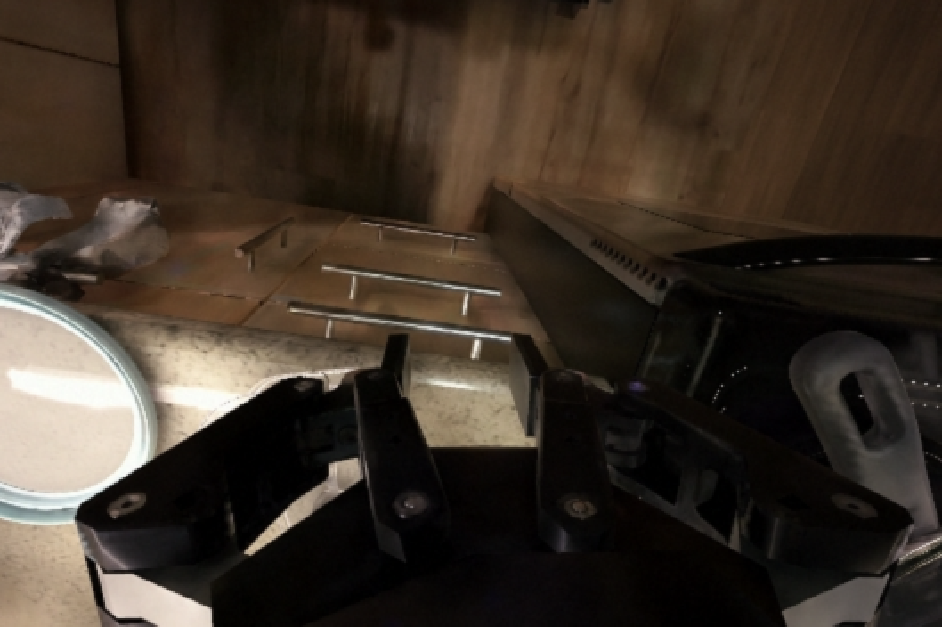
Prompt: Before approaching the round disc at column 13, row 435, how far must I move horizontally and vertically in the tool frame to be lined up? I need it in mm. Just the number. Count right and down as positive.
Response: (-315, 113)

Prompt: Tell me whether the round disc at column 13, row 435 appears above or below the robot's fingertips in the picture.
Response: below

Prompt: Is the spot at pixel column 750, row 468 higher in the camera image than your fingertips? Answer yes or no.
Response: no

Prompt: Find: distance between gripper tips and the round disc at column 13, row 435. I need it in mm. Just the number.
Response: 359

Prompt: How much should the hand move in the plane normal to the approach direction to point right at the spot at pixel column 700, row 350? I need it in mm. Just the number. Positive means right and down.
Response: (138, 25)

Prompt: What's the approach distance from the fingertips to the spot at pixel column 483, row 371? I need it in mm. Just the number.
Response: 137

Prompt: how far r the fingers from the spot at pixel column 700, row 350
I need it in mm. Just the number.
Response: 157

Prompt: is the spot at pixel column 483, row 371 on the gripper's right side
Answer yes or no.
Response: yes

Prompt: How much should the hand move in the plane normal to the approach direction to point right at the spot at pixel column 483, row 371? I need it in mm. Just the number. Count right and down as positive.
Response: (26, 67)

